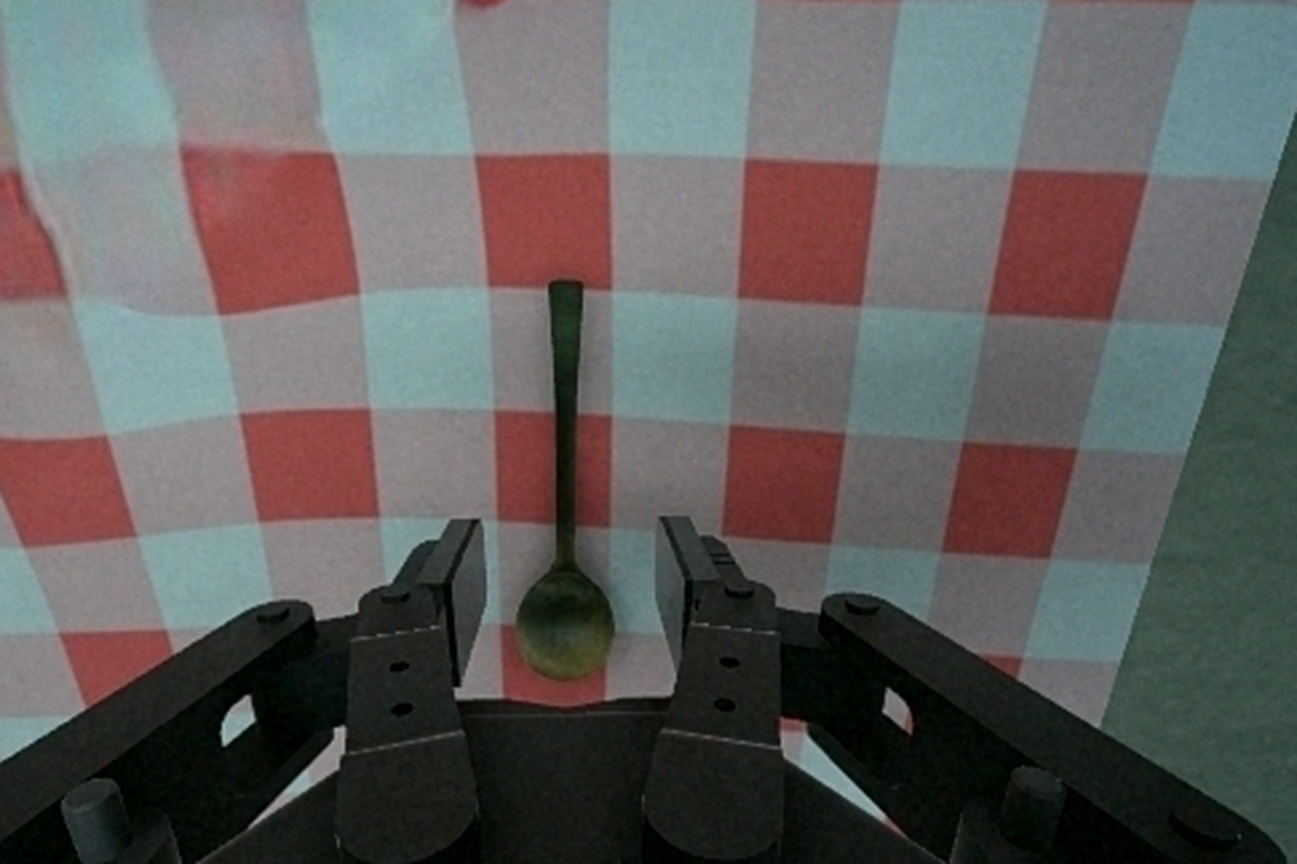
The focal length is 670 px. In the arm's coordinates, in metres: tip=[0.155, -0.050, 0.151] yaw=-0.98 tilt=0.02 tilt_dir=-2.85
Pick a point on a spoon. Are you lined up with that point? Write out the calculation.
Spoon: pixel (573, 613)
Where the gripper would land: (572, 467)
Offset right in the image ≈ 0.000 m
Offset up in the image ≈ -0.056 m
Image right, in the arm's axes = (cos(yaw), sin(yaw)) = (cos(-0.98), sin(-0.98)) = (0.557, -0.830)
Image up, in the arm's axes = (-sin(yaw), cos(yaw)) = (0.830, 0.557)
Move = offset right × image right + offset up × image up = 0.000 × (0.557, -0.830) + (-0.056) × (0.830, 0.557) = (-0.046, -0.031) m
Target = tip + move = (0.155, -0.050) + (-0.046, -0.031) = (0.109, -0.081) m
Distance to move = √((-0.046)² + (-0.031)²) = 0.055 m
Lined up (within 0.02 m)? 0.055 ≥ 0.02, so no
